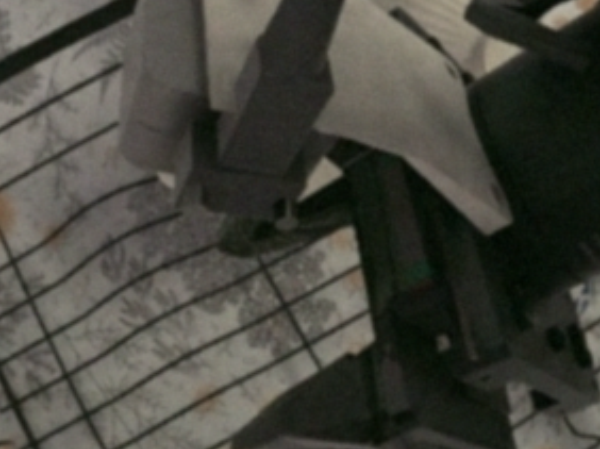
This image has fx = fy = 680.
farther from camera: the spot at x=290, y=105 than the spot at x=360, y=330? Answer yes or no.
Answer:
no
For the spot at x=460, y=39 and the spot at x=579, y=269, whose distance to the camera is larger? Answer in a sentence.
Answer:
Checking the spot at x=460, y=39 against the spot at x=579, y=269, the farther from the camera turns out to be the spot at x=460, y=39.
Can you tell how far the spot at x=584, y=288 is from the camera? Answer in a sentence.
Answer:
The range from the camera to the spot at x=584, y=288 is 36.2 cm.
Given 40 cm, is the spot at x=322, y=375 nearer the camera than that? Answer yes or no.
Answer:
yes
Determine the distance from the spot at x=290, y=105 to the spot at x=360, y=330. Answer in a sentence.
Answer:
distance from the spot at x=290, y=105 to the spot at x=360, y=330 is roughly 32.8 cm
